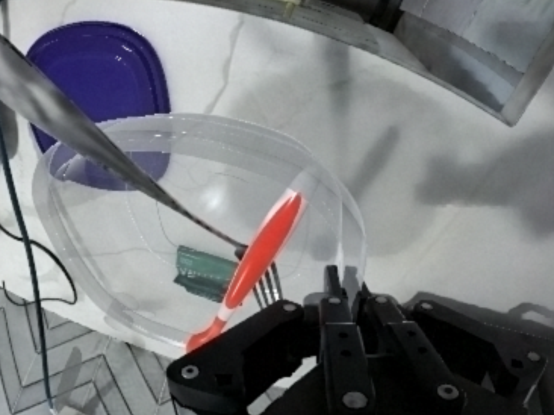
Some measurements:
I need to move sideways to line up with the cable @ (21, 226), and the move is 34 cm to the left.
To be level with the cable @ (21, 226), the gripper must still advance 13 cm.
